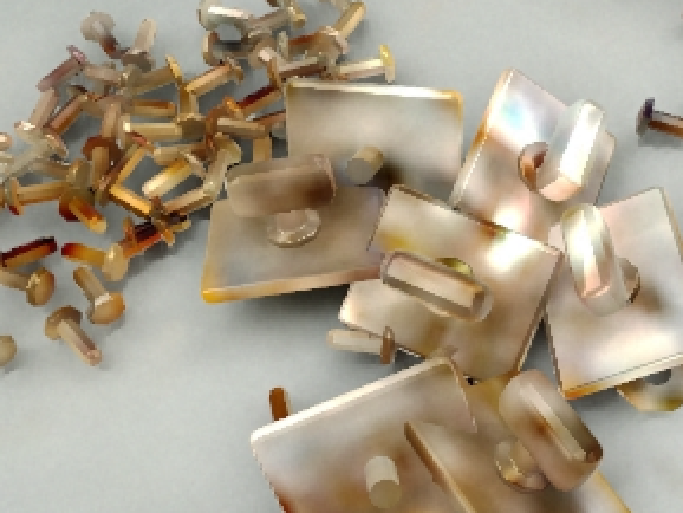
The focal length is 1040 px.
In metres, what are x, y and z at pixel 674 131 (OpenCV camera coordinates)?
(0.048, -0.018, 0.146)

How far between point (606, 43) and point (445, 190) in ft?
0.130

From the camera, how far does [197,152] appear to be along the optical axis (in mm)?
157

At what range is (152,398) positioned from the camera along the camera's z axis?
145mm

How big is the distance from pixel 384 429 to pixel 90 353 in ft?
0.153

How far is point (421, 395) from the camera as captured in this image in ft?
0.392

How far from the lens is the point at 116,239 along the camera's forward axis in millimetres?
160

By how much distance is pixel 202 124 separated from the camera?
163 mm

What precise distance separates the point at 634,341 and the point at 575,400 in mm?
12

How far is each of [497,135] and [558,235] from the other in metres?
0.016

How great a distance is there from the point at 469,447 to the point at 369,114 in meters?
0.049

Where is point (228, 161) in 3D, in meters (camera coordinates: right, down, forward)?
(-0.017, -0.014, 0.158)

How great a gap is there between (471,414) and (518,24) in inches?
2.86

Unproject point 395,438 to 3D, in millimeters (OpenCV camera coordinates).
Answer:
(6, 21, 121)

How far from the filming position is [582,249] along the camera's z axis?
0.122 m

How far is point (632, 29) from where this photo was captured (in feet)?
0.528

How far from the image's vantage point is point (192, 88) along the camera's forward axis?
166 mm

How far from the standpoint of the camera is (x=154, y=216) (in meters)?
0.153
